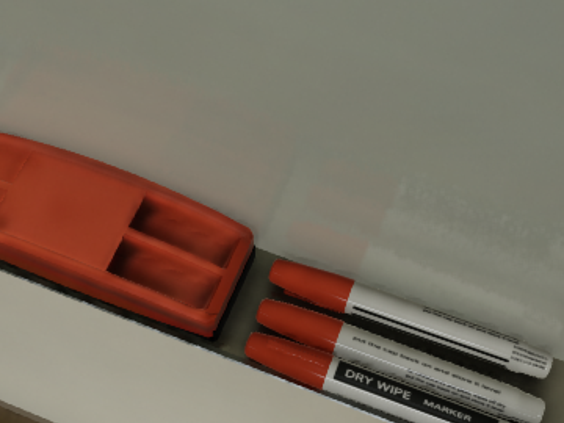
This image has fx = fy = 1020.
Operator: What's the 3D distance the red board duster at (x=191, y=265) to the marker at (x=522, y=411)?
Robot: That's roughly 16.3 cm.
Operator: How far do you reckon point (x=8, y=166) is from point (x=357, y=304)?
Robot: My estimate is 18.1 cm.
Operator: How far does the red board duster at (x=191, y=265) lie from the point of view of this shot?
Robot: It's 47.5 cm away.
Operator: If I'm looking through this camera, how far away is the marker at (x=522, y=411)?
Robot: Looks like 46.0 cm.
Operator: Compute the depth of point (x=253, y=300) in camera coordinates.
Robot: Maybe 49.6 cm.
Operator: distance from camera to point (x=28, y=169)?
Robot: The camera is 49.0 cm from point (x=28, y=169).
